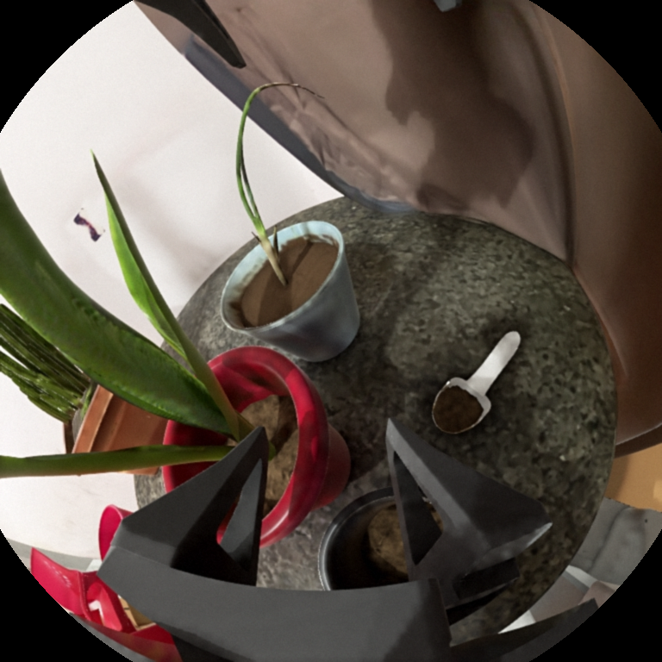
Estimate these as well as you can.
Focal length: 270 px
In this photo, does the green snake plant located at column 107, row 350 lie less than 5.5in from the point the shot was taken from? yes
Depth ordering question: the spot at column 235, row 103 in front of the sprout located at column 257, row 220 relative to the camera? no
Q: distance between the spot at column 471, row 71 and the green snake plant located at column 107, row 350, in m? approximately 0.331m
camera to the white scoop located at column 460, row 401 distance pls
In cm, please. approximately 20.4cm
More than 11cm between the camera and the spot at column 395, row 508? yes
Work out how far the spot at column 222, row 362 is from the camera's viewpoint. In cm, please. approximately 19.1cm
